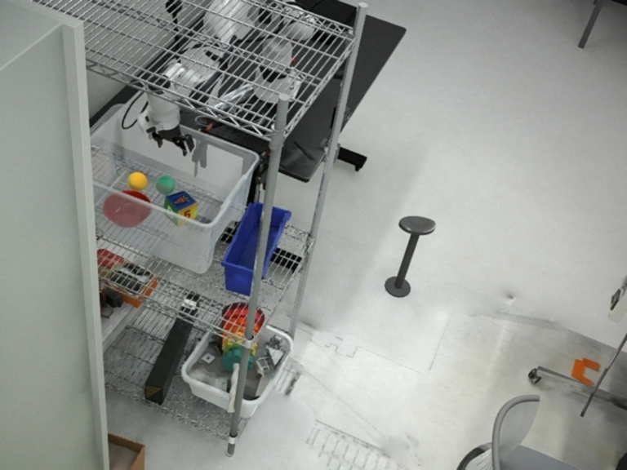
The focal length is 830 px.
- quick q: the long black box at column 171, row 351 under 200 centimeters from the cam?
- Nope
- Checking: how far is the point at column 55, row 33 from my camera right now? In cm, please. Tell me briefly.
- About 107 centimeters.
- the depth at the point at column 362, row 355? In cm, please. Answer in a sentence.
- The depth is 343 centimeters.
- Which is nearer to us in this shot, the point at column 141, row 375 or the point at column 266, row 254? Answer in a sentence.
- The point at column 266, row 254 sits closer.
